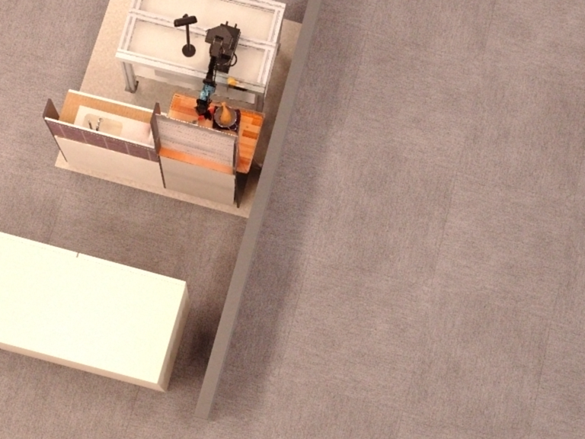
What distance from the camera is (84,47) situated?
4648 millimetres

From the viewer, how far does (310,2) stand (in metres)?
3.970

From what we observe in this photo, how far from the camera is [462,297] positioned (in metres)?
4.513

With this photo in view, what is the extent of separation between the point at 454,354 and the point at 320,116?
1322mm

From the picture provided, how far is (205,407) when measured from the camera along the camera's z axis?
3.556 metres

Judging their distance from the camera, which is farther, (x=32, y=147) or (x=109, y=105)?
(x=32, y=147)

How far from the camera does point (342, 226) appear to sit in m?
4.545

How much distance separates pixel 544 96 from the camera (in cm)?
478.5

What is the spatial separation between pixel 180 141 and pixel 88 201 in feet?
2.764

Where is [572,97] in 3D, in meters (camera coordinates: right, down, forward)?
(1.424, -0.622, 4.797)

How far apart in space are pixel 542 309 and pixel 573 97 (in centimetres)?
110.8

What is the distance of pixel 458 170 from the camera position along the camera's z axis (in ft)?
15.283

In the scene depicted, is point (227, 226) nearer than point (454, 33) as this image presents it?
Yes

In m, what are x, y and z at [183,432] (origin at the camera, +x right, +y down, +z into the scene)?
(-0.491, 0.963, 4.267)

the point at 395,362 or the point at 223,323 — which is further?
the point at 395,362

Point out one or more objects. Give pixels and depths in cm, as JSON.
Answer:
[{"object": "silver metal container", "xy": [216, 116], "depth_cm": 402.0}]

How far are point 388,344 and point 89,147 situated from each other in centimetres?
164.6

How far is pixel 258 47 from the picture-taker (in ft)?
13.597
